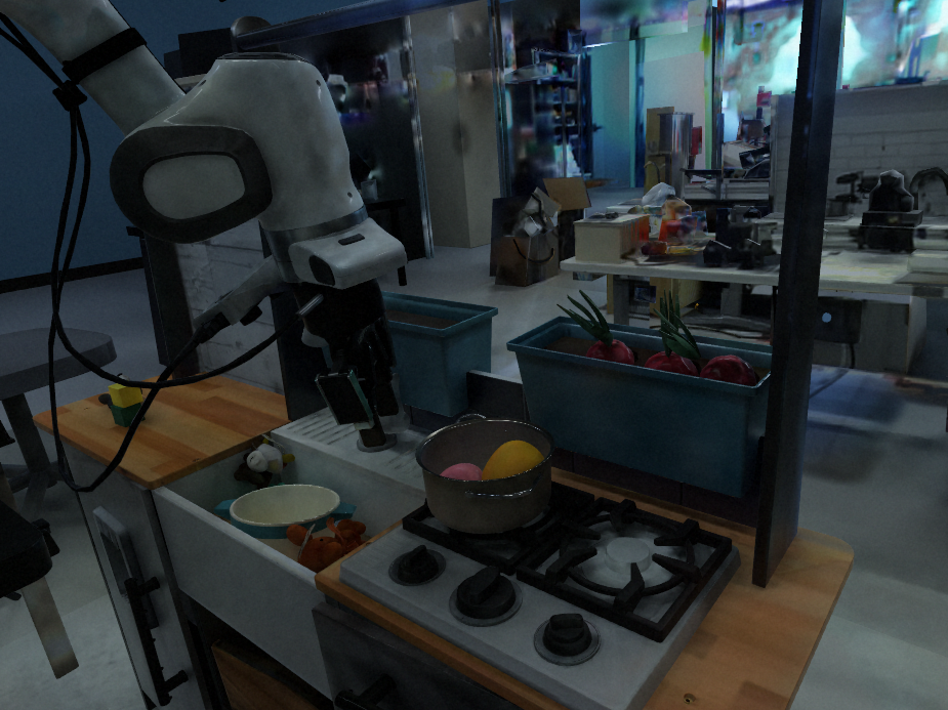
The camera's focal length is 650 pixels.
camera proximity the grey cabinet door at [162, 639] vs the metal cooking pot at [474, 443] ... metal cooking pot
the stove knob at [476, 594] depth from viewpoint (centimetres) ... 50.4
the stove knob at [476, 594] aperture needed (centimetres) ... 4.7
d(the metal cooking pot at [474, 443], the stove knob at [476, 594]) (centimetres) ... 19.1
